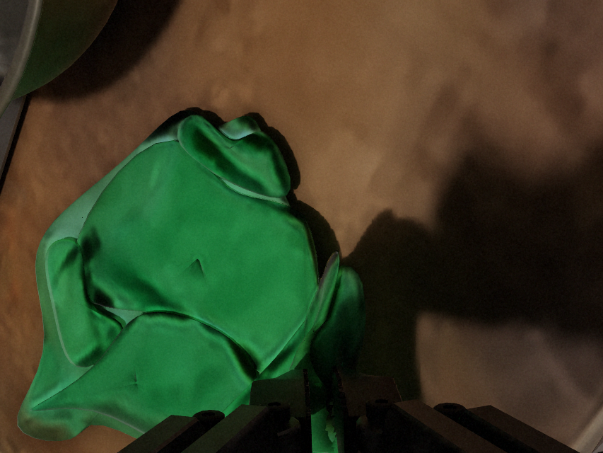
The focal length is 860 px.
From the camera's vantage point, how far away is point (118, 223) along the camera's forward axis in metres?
0.345

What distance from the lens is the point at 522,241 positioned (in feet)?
0.820

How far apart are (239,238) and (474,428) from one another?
16.7 centimetres

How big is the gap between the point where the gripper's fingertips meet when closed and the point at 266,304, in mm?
67

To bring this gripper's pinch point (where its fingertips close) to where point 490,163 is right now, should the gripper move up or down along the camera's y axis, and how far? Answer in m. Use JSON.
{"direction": "up", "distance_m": 0.059}

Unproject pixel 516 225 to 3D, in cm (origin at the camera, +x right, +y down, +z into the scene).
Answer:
(6.2, 0.0, 25.0)

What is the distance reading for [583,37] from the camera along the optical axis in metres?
0.232

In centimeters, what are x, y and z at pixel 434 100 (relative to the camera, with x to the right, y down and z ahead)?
(4.0, -3.8, 26.2)

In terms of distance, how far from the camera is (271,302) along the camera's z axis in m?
0.300

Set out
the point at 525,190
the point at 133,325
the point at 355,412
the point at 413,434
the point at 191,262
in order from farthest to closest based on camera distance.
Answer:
the point at 133,325, the point at 191,262, the point at 525,190, the point at 355,412, the point at 413,434

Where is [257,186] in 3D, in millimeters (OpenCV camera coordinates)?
(-15, -14, 298)

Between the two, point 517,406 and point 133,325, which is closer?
point 517,406

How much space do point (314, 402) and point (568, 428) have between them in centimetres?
7.8

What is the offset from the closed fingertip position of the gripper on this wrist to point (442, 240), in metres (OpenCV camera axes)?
(0.039, -0.037, 0.028)

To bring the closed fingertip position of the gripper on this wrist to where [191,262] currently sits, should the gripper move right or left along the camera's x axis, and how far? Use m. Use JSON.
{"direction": "left", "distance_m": 0.046}

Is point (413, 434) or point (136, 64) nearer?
point (413, 434)

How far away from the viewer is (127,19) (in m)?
0.339

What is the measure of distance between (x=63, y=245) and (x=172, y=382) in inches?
3.12

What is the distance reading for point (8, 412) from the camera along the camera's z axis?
1.390 feet

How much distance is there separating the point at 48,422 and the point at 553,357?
244 millimetres

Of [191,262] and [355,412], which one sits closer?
[355,412]

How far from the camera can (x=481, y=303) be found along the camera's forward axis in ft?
0.854

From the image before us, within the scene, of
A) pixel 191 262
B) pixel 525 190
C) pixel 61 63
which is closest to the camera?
pixel 525 190

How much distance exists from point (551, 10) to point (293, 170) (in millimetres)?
102

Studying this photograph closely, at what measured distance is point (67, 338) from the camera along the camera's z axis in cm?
37.1

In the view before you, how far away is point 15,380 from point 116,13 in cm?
18.8

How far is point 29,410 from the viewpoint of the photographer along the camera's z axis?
402 millimetres
